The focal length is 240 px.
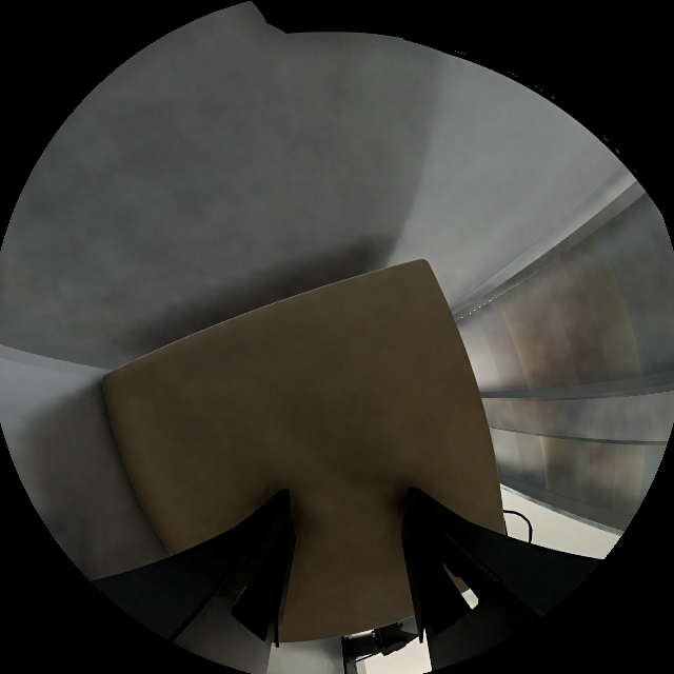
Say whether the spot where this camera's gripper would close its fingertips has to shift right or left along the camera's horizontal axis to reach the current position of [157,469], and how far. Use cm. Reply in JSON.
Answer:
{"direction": "left", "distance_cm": 8.3}

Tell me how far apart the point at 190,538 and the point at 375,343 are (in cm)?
12.5

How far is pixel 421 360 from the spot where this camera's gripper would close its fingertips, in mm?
63

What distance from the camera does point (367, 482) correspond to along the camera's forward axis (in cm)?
7.9

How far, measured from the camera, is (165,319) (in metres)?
0.10

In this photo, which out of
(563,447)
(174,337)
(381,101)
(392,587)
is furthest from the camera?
(563,447)

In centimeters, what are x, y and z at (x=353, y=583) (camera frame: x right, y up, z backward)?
(0.8, -11.5, -6.9)

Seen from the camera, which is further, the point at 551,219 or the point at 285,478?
the point at 551,219

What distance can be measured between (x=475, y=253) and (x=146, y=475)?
25.6 centimetres

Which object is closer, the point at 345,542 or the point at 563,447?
the point at 345,542

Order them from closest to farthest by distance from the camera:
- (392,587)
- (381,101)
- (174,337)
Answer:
(381,101) < (392,587) < (174,337)

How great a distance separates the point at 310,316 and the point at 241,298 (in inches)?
1.75

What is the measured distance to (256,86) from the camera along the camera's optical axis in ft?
0.09

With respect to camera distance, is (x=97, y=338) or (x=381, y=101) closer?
(x=381, y=101)

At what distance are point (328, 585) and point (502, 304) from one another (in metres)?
0.39

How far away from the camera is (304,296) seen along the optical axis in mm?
91

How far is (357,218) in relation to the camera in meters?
0.08

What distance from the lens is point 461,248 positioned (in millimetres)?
145

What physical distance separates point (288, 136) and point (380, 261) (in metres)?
0.10

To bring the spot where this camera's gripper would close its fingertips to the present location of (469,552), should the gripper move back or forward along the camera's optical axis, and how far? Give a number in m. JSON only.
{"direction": "back", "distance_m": 0.045}

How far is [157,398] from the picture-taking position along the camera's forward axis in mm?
79

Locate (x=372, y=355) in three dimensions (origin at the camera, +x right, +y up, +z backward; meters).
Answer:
(0.013, -0.007, -0.088)

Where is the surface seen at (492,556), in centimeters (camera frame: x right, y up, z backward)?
(3.2, -4.5, -2.7)

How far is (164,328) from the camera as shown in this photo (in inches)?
4.04

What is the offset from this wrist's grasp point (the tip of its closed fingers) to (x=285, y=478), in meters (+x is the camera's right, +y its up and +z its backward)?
(-0.023, 0.011, -0.002)

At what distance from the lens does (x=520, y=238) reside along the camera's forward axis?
0.16 m

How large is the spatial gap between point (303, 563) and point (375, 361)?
0.10 metres
